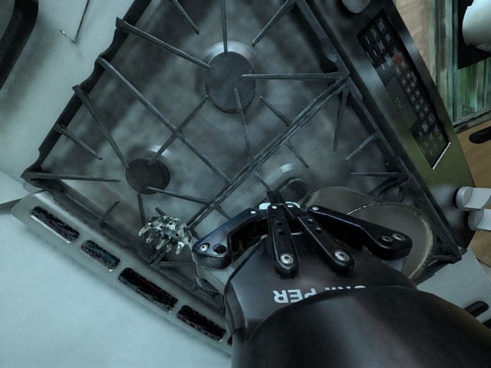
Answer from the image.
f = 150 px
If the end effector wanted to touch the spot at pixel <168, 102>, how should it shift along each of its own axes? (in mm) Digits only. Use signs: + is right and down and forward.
(-181, -127, +185)
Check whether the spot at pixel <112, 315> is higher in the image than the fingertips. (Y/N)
N.
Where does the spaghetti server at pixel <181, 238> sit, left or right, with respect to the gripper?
left
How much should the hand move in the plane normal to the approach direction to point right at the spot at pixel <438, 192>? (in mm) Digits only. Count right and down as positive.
(+367, +45)
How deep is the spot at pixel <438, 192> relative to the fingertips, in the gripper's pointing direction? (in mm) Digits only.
120
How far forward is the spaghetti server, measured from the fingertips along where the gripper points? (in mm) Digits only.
93
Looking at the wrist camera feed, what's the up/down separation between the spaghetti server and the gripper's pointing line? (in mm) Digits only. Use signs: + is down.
+128
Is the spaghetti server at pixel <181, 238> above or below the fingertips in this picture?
Below.
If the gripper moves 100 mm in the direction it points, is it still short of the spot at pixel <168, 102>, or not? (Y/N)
Y.
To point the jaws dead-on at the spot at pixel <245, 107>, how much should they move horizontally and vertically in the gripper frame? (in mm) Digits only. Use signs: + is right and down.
(-26, -116)
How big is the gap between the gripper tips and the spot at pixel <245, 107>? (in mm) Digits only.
208
